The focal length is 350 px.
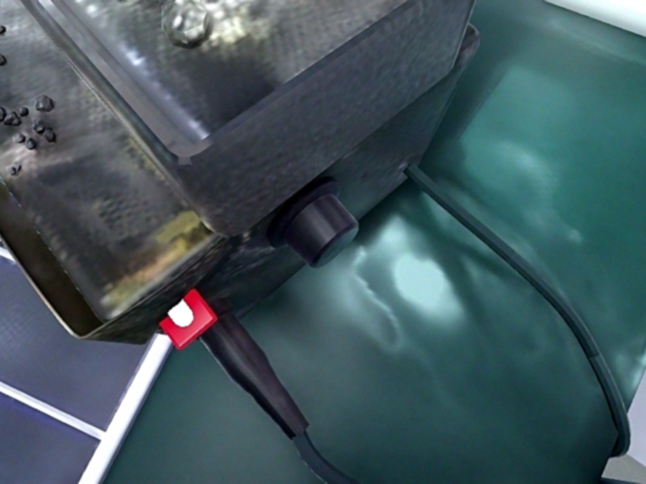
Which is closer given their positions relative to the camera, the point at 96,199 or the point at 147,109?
the point at 147,109

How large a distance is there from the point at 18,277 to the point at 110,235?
10.8 cm

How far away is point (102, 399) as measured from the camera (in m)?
0.133

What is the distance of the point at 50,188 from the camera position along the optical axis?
8.0cm

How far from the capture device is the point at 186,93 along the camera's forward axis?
64 mm

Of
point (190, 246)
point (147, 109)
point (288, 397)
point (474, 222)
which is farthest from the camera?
point (474, 222)

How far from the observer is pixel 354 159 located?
0.316ft

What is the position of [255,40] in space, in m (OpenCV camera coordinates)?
(-0.013, -0.039, 0.068)

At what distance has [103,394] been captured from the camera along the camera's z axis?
5.26 inches

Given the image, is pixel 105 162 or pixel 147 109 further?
pixel 105 162

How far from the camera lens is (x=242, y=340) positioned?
0.329ft

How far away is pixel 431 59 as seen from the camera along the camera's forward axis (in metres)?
0.079

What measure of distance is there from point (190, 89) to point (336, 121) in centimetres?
2.7

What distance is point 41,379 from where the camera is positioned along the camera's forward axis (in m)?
0.135

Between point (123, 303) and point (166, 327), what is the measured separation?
0.043 ft

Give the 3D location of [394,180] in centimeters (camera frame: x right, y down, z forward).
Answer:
(3.0, -2.6, 14.8)

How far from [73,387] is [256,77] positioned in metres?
0.136
